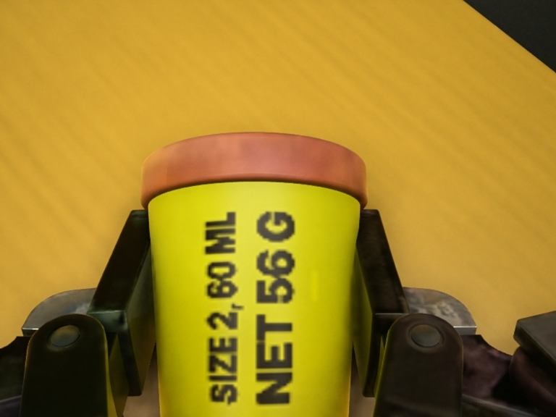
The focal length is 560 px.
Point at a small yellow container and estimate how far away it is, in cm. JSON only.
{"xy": [275, 319], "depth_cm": 10.0}
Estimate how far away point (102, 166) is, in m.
0.16
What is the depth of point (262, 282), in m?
0.10
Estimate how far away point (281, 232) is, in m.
0.10
